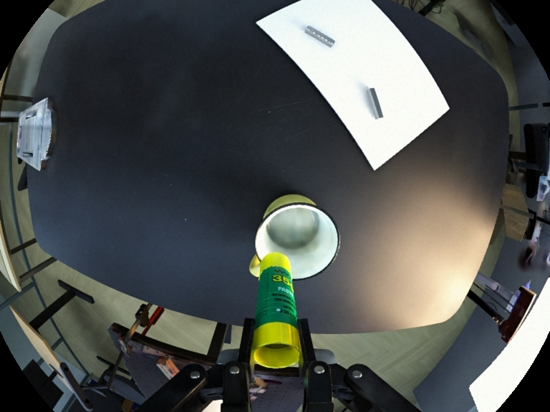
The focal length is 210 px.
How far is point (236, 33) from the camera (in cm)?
24.2
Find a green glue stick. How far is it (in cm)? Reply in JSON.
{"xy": [276, 289], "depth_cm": 14.6}
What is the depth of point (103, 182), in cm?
29.6
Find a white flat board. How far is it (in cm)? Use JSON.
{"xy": [334, 60], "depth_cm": 24.9}
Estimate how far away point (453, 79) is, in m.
0.245
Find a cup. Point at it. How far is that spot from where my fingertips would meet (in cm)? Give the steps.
Where the fingertips would meet: at (276, 328), depth ≈ 12.5 cm
Cup: at (316, 236), depth ≈ 29.6 cm
Ahead = object depth − fingertip depth = 29.6 − 12.5 = 17.1 cm
Right of the fingertips ≈ 6.0 cm
Down from the fingertips ≈ -3.9 cm
Straight-line distance = √(ahead² + right² + down²) = √(17.1² + 6.0² + (-3.9)²) = 18.5 cm
